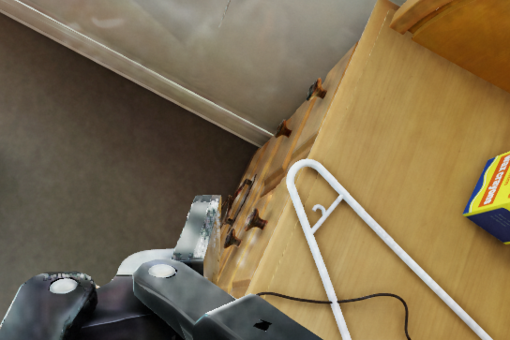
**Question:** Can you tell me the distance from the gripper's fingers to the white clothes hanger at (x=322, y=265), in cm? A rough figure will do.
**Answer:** Approximately 38 centimeters.

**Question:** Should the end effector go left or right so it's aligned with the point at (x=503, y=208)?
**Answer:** Right.

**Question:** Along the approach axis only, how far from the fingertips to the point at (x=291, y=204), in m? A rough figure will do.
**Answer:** 0.35 meters.

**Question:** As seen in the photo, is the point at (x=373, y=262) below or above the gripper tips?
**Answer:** In the photo, the point at (x=373, y=262) is below the gripper tips.

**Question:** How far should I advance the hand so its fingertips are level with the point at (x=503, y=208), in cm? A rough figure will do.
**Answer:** 33 centimeters ahead.

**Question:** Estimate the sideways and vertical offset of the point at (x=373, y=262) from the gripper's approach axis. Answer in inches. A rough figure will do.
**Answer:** The gripper should go 3 inches to the right and 8 inches down.

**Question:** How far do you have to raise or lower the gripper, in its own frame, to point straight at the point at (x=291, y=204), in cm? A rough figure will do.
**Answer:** The TCP, moving up or down in the gripper's own frame to center on the point at (x=291, y=204), needs to go 16 centimeters down.

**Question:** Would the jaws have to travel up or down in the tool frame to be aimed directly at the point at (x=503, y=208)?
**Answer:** For pointing at the point at (x=503, y=208), the required vertical shift in gripper coordinates is down.

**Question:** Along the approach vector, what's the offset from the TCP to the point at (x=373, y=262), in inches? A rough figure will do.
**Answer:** Roughly 13 inches ahead of the tips.

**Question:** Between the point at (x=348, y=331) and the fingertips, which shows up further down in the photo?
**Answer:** In the photo, the point at (x=348, y=331) appears further down.

